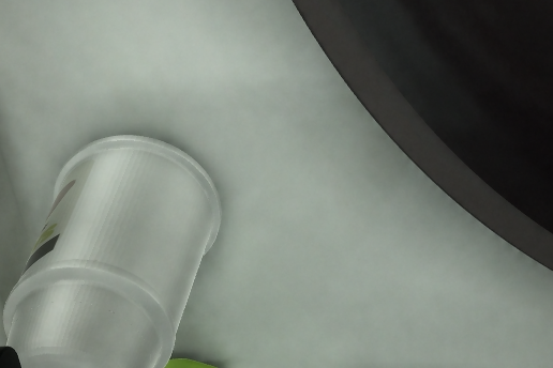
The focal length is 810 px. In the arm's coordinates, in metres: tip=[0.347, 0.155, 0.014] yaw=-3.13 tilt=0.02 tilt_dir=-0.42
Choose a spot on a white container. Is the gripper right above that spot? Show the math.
White container: pixel (157, 240)
Spot straight below the gripper: (319, 75)
Offset right in the image ≈ -0.037 m
Offset up in the image ≈ -0.027 m
Image right, in the arm's axes = (cos(yaw), sin(yaw)) = (cos(-3.13), sin(-3.13)) = (-1.000, -0.012)
Image up, in the arm's axes = (-sin(yaw), cos(yaw)) = (0.012, -1.000)
Move = offset right · image right + offset up · image up = -0.037 · (-1.000, -0.012) + (-0.027) · (0.012, -1.000) = (0.037, 0.027) m
Goal = tip + move = (0.347, 0.155) + (0.037, 0.027) = (0.384, 0.182) m
Length of the move = √(0.037² + 0.027²) = 0.046 m
Lined up (within 0.02 m)? 0.046 ≥ 0.02, so no
